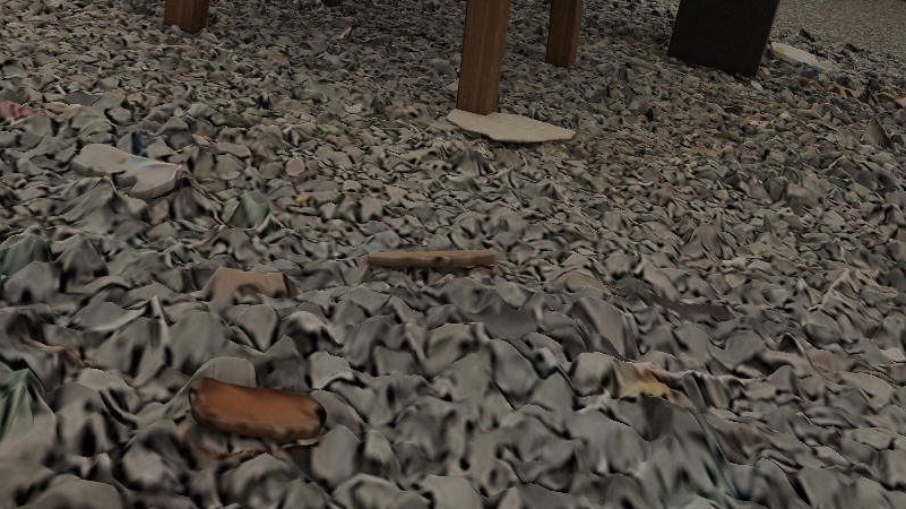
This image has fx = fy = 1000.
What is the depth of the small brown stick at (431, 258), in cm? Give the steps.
Physical size ≈ 8.9 cm
Endpoints: (366, 260), (495, 257)
Apparent size = √((495 − 366)² + (260 − 257)²) = 129 px
Distance = focal length × physical size / apparent size = 1000 × 8.9 / 129 = 69.0 cm
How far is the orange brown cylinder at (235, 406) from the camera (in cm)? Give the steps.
Physical size ≈ 6.2 cm
Endpoints: (187, 398), (324, 423)
Apparent size = √((324 − 187)² + (423 − 398)²) = 139 px
Distance = focal length × physical size / apparent size = 1000 × 6.2 / 139 = 44.6 cm
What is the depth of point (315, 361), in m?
0.517
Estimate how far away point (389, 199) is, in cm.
77.7
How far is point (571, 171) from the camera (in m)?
0.938
